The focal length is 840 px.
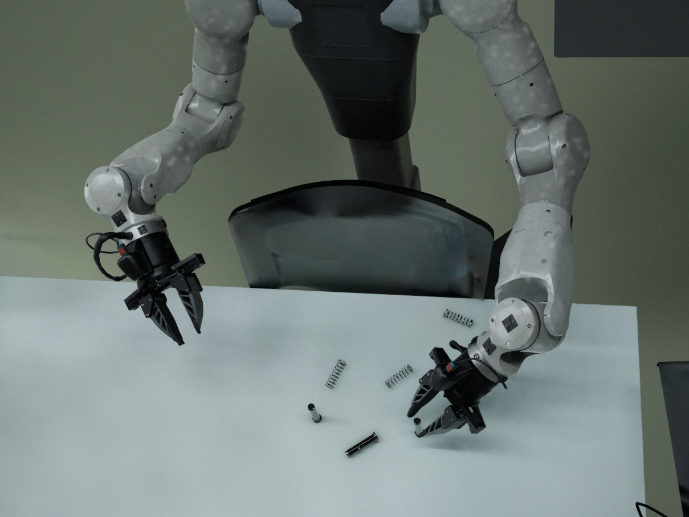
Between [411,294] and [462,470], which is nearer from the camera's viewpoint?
[462,470]

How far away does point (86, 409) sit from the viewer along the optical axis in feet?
4.94

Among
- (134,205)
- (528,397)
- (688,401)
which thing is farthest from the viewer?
(528,397)

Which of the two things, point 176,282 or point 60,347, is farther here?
point 60,347

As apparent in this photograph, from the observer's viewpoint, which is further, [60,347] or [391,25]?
[60,347]

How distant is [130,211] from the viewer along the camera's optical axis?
1.28m

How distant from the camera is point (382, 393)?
1.44 metres

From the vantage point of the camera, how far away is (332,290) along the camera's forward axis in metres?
1.59

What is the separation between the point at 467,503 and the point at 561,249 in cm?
42.8

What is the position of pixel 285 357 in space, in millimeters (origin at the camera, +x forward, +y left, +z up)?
(1499, 105, -177)

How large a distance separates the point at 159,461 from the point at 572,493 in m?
0.68

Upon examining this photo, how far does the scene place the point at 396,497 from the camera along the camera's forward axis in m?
1.34

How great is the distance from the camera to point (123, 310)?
1.60m

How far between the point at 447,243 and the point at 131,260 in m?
0.54

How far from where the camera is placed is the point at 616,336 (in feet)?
4.68

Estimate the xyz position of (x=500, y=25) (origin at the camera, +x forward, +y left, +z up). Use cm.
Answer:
(125.0, -23.4, 34.9)

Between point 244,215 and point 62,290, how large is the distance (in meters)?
0.43

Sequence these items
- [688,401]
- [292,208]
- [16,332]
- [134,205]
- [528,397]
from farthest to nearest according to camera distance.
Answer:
[16,332]
[292,208]
[528,397]
[134,205]
[688,401]

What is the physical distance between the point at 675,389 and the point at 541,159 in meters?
0.40

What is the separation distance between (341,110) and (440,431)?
23.21 inches

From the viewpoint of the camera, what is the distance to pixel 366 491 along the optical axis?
1356 millimetres

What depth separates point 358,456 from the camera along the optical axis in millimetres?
1388

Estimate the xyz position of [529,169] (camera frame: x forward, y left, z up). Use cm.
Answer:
(134.2, -29.6, 14.3)
